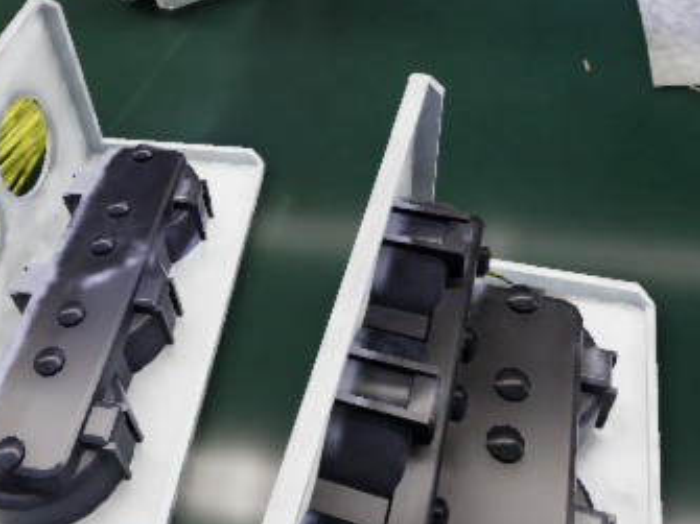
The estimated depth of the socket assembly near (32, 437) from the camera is 212mm.
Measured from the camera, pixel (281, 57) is 370mm away.
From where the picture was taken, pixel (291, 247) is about 291mm away.
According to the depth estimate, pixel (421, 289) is 198mm from the camera.
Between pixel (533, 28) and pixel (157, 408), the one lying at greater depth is pixel (533, 28).
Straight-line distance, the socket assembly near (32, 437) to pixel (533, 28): 305mm.
